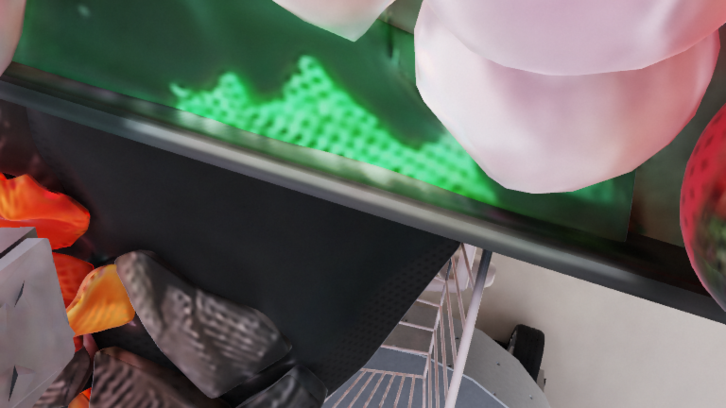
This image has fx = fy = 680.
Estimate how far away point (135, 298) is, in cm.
51.3
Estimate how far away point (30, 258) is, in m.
0.070
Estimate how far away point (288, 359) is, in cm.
51.4
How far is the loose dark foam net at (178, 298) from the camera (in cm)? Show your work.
Actual size ≈ 13.1 cm
Endpoints: (131, 251), (255, 374)
Size in the image = √((255 − 131)² + (374 − 251)²) = 175 px
Depth = focal length × actual size ÷ size in the image = 680 × 13.1 ÷ 175 = 50.9 cm
